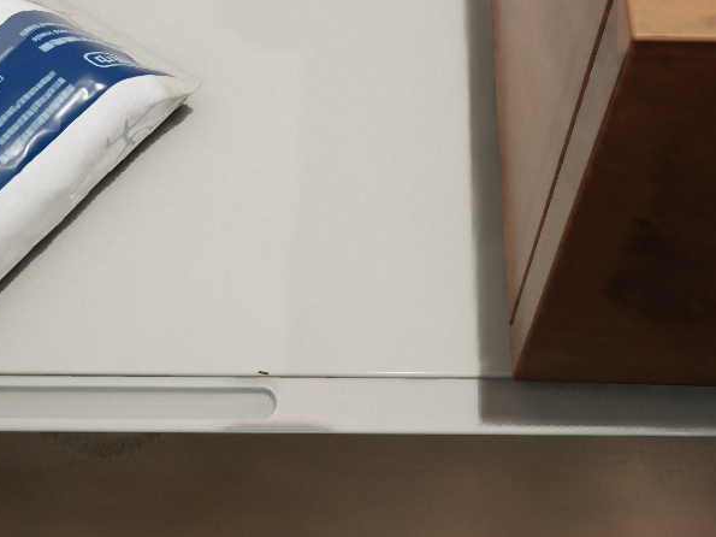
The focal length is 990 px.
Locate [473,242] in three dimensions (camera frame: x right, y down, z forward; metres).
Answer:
(0.036, -0.008, 0.313)

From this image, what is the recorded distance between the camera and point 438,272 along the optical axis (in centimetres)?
30.8

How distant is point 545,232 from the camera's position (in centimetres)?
23.9

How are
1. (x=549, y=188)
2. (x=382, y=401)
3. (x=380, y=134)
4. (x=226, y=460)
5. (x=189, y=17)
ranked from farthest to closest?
(x=189, y=17)
(x=380, y=134)
(x=226, y=460)
(x=382, y=401)
(x=549, y=188)

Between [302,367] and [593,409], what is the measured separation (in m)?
0.085

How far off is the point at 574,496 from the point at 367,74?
0.163 m

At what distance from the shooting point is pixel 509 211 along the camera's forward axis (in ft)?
0.990

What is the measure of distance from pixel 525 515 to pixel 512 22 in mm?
179

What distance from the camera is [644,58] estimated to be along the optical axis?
16.7cm

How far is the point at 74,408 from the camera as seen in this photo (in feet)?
0.954

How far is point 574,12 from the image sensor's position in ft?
0.692

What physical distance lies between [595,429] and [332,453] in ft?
0.255

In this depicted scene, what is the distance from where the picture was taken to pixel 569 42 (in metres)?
0.215

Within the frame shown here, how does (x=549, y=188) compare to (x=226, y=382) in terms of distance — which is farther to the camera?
(x=226, y=382)

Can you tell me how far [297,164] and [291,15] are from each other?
0.219 ft

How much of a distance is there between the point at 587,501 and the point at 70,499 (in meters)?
0.183

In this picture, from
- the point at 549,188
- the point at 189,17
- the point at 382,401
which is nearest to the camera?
the point at 549,188

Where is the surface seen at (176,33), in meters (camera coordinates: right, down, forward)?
(-0.066, -0.085, 0.356)

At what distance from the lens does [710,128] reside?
0.184 meters

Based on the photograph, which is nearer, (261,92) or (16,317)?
(16,317)

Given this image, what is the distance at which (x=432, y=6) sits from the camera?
0.362 meters

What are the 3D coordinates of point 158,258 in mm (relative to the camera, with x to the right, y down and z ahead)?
(-63, -3, 310)

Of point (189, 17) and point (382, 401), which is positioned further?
point (189, 17)
